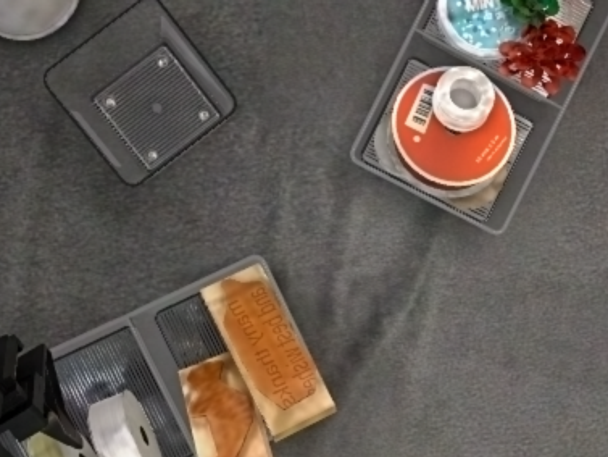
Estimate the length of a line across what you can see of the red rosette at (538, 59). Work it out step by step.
Real size ≈ 5.4 cm
Endpoints: (526, 86), (556, 21)
Apparent size = √((556 - 526)² + (86 - 21)²) = 72 px
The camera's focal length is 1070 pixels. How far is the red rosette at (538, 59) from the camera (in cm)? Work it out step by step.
Distance = focal length · real size / apparent size = 1070 · 5.4 / 72 = 80.2 cm
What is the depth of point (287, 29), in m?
0.852
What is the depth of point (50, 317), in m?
0.848
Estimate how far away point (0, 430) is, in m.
0.635
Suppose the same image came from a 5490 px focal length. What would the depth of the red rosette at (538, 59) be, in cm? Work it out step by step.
Distance = focal length · real size / apparent size = 5490 · 5.4 / 72 = 411.8 cm
